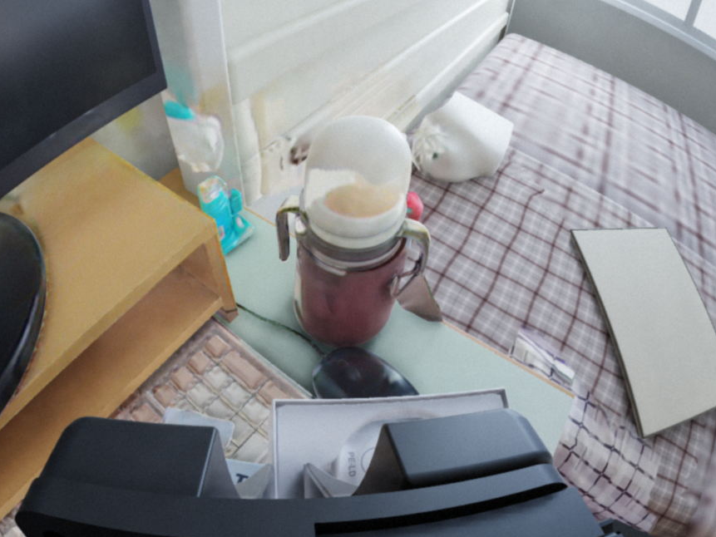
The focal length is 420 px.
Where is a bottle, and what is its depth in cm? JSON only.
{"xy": [324, 281], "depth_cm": 27.9}
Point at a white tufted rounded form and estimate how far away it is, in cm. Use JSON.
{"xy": [481, 145], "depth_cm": 72.7}
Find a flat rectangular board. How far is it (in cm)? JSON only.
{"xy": [661, 343], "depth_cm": 50.7}
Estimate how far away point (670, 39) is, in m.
1.046
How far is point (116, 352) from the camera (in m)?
0.294
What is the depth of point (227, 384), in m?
0.304
